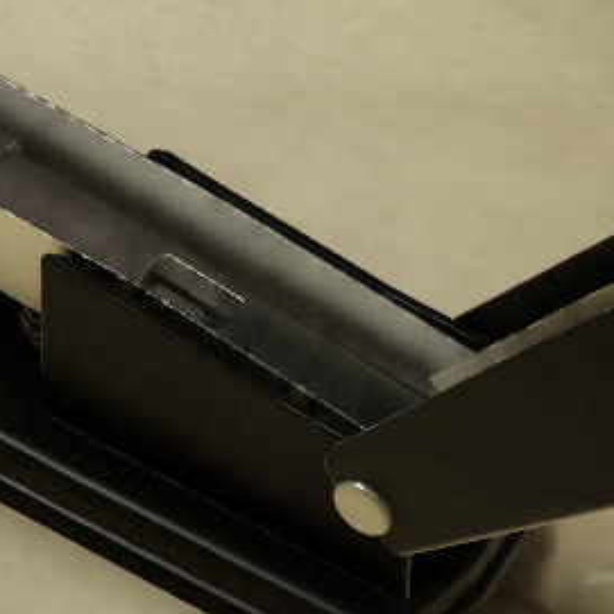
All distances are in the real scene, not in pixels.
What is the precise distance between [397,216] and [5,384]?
0.175 ft

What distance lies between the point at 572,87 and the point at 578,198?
0.057ft

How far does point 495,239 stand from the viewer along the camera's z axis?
0.59 meters

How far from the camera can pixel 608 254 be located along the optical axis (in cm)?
52.5

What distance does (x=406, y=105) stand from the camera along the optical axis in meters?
0.60

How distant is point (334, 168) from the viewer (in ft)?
1.96

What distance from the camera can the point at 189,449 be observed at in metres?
0.55

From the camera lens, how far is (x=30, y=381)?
1.852 feet

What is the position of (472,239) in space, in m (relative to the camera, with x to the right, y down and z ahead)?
(0.018, -0.007, 0.591)

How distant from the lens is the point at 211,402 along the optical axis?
54.3cm

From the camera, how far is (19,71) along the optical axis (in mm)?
606

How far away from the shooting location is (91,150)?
1.833 feet

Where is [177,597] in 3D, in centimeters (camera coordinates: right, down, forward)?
(-1.3, 3.0, 55.5)

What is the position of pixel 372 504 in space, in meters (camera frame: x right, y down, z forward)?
(0.006, 0.019, 0.533)
